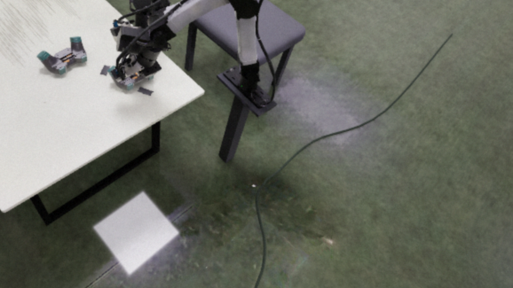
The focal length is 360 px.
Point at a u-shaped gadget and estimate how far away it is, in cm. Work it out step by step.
Pixel: (56, 65)
Edge pixels: (44, 66), (83, 47)
Span in the image = √((83 - 44)² + (66 - 47)²) = 43 px
Real span ≈ 14.3 cm
Depth = focal length × real span / span in the image = 360 × 14.3 / 43 = 119.7 cm
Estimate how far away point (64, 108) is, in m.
1.15
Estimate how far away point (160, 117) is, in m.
1.19
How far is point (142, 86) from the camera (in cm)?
125.7
